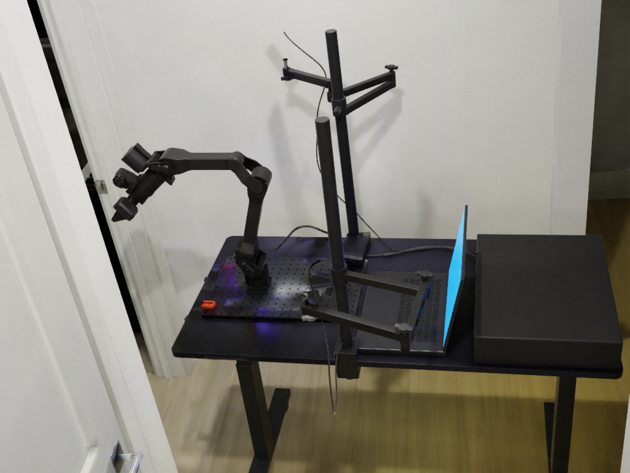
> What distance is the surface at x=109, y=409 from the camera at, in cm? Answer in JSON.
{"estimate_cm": 172}
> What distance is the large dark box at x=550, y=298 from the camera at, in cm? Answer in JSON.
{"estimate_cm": 210}
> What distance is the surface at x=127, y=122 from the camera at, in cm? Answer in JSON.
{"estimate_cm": 281}
